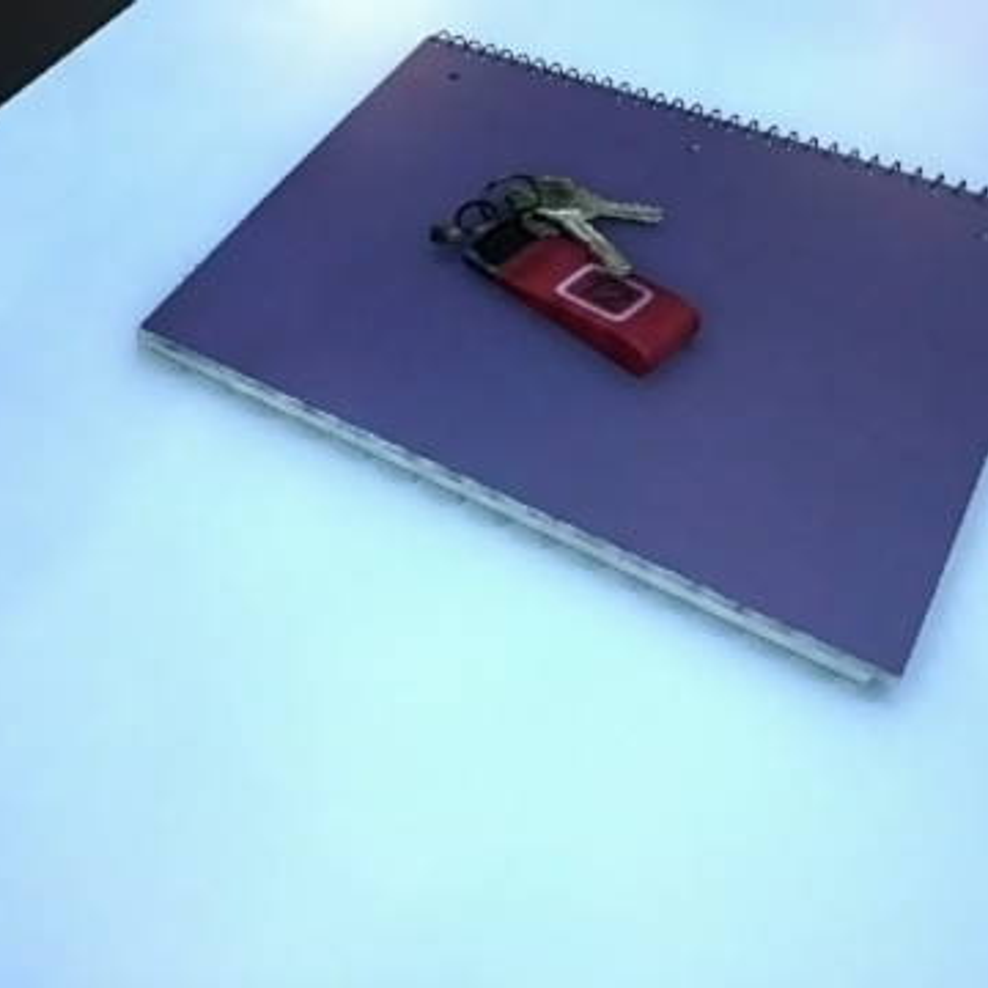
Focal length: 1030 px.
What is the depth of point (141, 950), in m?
0.259
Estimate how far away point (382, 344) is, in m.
0.352
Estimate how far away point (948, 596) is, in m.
0.298
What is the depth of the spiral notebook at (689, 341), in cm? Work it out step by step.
Actual size ≈ 26.5 cm
Endpoints: (277, 182), (987, 456)
Size in the image = √((987 - 277)² + (456 - 182)²) = 761 px
Depth = focal length · actual size / size in the image = 1030 · 26.5 / 761 = 35.9 cm
